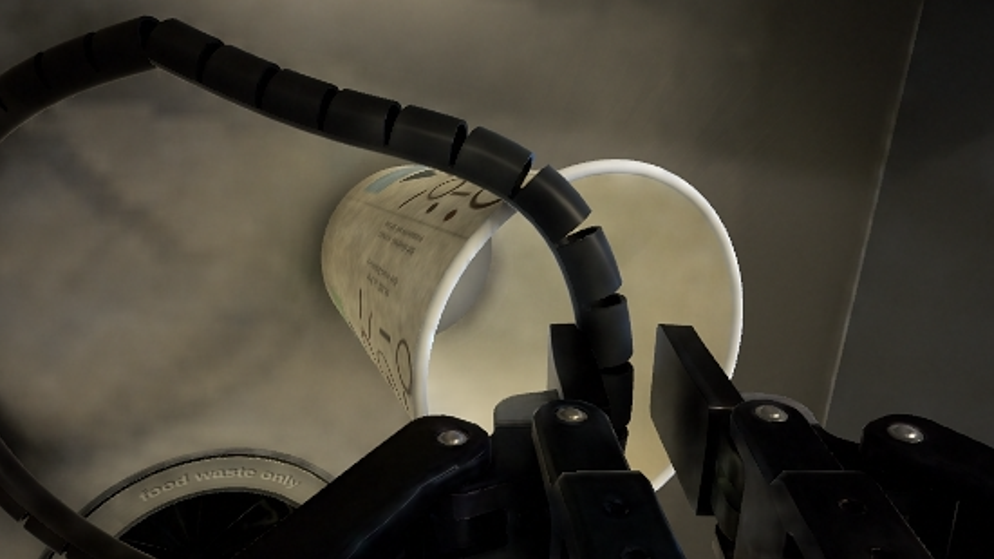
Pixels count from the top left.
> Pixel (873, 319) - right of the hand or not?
yes
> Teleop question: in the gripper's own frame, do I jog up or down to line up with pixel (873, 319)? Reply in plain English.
In the end effector's frame, pointing straight at pixel (873, 319) requires the gripper to move down.
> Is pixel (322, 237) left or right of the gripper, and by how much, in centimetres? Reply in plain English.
The lateral offset of pixel (322, 237) from the gripper fingertips is 8 centimetres left.
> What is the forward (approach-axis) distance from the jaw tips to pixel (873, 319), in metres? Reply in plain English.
The forward offset of pixel (873, 319) from the gripper's fingertips along the tool axis is 0.19 metres.
